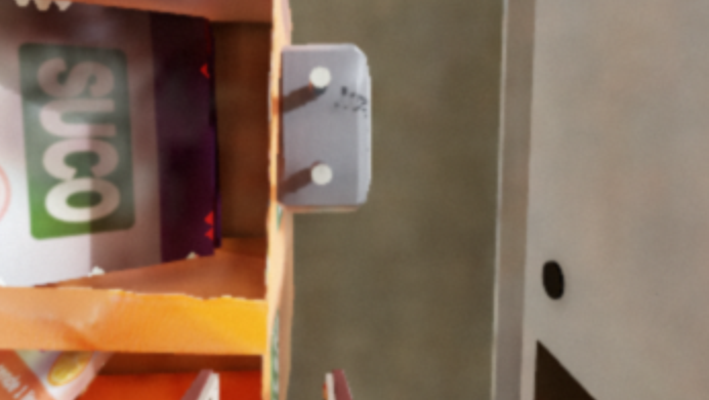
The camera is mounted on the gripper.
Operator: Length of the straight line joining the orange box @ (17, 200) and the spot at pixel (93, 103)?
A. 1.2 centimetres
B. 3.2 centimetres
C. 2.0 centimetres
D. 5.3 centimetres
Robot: B. 3.2 centimetres
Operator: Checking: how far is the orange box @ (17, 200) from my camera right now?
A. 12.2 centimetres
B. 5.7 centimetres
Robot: A. 12.2 centimetres
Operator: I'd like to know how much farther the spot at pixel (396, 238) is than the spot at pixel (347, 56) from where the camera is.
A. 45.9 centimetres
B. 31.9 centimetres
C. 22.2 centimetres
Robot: B. 31.9 centimetres
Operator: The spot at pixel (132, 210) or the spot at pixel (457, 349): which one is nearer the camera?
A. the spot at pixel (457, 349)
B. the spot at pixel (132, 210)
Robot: B. the spot at pixel (132, 210)
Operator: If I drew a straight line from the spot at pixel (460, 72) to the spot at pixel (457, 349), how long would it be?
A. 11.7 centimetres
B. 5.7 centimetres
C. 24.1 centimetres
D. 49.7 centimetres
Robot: C. 24.1 centimetres
